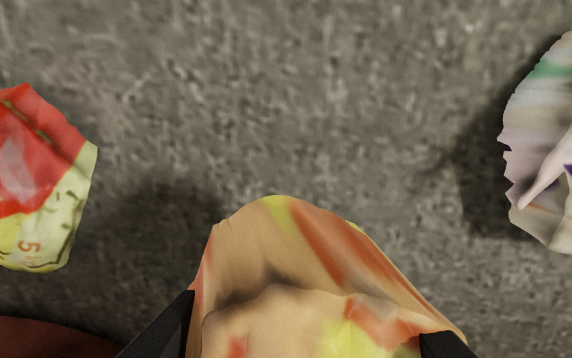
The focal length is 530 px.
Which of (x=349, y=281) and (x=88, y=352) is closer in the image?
(x=349, y=281)

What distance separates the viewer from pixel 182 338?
9.8 cm

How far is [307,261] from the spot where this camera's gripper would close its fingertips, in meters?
0.025

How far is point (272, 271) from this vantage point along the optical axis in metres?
0.087

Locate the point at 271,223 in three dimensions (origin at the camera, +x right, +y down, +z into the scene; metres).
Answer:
(-0.003, 0.009, 0.105)

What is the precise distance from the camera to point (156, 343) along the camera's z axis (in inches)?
3.45

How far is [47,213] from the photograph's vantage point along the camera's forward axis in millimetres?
173

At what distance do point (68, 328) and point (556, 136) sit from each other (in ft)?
0.675

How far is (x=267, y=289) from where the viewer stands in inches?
3.29

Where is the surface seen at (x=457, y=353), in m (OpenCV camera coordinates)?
(0.026, 0.026, 0.079)

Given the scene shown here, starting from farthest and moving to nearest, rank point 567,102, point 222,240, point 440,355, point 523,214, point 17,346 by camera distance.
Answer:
point 17,346, point 523,214, point 567,102, point 222,240, point 440,355

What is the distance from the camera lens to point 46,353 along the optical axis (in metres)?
0.218

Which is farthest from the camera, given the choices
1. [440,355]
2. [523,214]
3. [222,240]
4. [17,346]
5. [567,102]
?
[17,346]

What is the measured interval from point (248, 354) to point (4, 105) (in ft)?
0.413

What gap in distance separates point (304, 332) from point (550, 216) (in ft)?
0.388

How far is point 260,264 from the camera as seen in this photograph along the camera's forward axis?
0.092 m

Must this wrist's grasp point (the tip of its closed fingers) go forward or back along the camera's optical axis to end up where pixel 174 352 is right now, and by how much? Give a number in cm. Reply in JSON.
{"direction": "back", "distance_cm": 2.1}

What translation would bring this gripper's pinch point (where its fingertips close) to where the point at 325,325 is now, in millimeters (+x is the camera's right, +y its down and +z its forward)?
(4, -6, -33)

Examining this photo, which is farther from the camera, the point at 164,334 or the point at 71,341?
the point at 71,341

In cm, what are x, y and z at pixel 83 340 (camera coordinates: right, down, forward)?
(-8.8, 7.0, 23.1)

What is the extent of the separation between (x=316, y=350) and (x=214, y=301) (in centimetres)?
2.0

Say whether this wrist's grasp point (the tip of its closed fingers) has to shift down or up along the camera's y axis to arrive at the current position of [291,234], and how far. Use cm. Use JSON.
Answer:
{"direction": "up", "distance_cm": 1.7}

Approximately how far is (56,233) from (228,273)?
0.341ft

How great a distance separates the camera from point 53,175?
0.172 m

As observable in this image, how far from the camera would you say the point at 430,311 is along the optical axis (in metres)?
0.091
